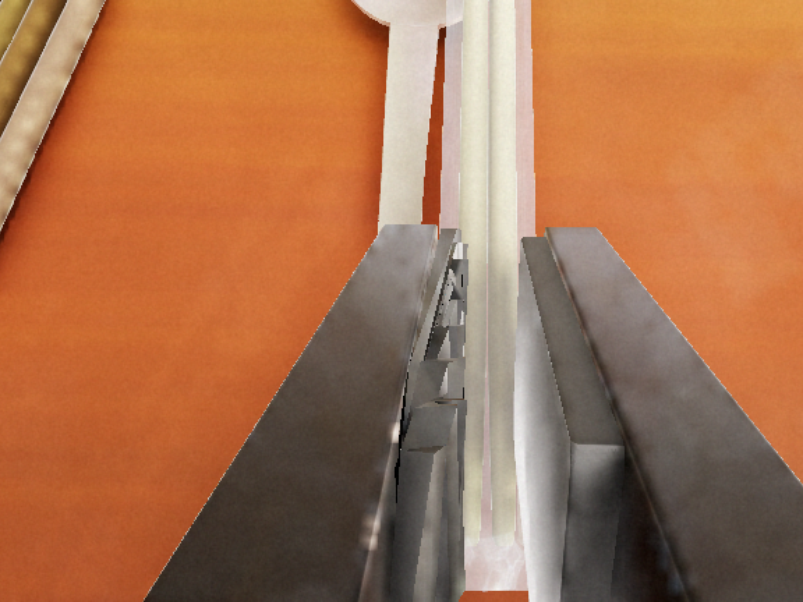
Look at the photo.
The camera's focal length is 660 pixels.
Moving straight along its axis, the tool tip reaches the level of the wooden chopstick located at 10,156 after 5.2 cm.
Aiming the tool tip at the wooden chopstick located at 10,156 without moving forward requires 9.1 cm left and 1.5 cm up.
